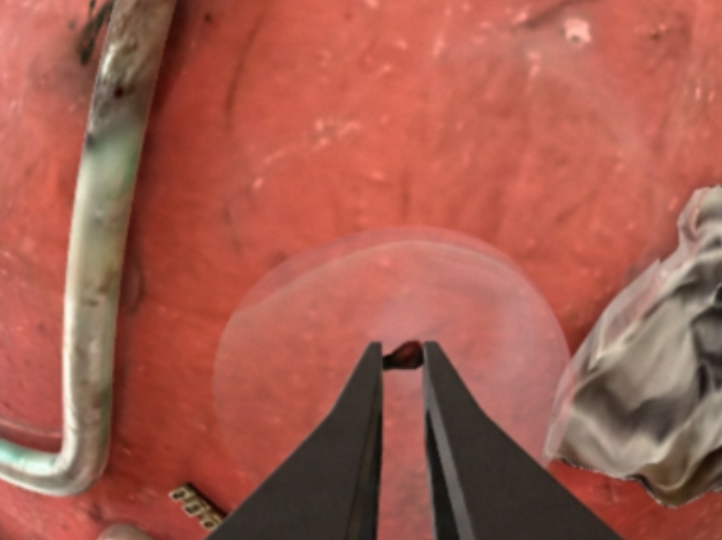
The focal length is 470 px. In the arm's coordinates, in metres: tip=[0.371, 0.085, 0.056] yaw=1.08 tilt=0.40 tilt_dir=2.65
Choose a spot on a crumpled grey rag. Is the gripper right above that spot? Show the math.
Crumpled grey rag: at (707, 375)
Where the gripper would land: (400, 292)
Gap right in the picture ~ 0.128 m
Gap up in the picture ~ -0.038 m
Picture right, in the arm's axes = (cos(yaw), sin(yaw)) = (cos(1.08), sin(1.08)) = (0.471, 0.882)
Picture up, in the arm's axes = (-sin(yaw), cos(yaw)) = (-0.882, 0.471)
Move = gap right * picture right + gap up * picture up = 0.128 * (0.471, 0.882) + (-0.038) * (-0.882, 0.471) = (0.094, 0.095) m
Goal = tip + move = (0.371, 0.085) + (0.094, 0.095) = (0.465, 0.180) m
Length of the move = sqrt(0.094**2 + 0.095**2) = 0.134 m
Lined up (within 0.02 m)? 0.134 >= 0.02, so no
